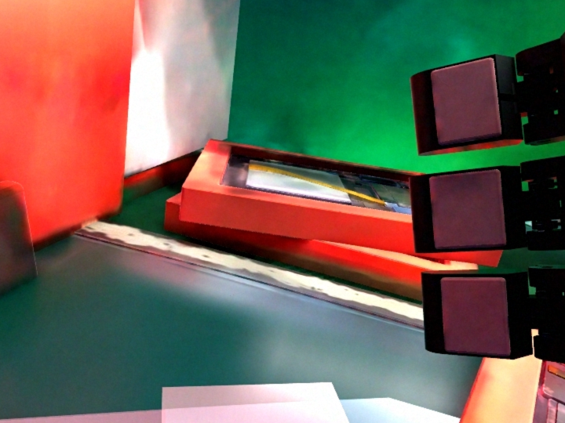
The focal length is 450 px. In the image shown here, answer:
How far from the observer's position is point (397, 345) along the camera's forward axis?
0.363m

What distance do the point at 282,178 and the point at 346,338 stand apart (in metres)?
0.229

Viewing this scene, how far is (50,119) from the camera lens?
37.9 cm

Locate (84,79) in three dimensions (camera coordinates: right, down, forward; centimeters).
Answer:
(-17.6, -11.7, 40.4)

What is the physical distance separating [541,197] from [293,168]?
17.71 inches

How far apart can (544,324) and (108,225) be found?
0.419 m

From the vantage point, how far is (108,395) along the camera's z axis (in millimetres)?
265

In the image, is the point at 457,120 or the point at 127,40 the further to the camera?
the point at 127,40

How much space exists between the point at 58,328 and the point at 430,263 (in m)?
0.328

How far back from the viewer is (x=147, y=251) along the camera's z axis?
1.420 feet

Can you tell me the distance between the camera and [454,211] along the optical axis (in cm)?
14.2

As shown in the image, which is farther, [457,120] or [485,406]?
[485,406]

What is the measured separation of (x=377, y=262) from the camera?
1.431ft

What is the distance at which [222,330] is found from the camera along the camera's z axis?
1.121 feet

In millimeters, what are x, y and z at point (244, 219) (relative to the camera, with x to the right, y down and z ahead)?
(-37, 8, 437)

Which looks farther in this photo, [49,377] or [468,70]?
[49,377]

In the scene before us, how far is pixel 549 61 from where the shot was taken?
0.133m
